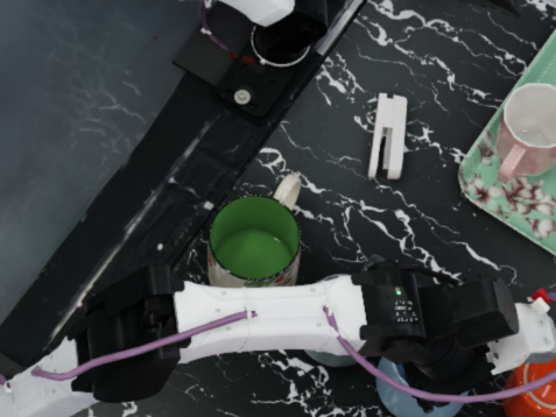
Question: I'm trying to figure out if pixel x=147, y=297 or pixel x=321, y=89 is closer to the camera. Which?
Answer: pixel x=147, y=297

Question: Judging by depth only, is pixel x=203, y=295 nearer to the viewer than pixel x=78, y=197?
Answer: yes

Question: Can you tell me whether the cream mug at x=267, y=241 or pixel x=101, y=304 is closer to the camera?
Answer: pixel x=101, y=304

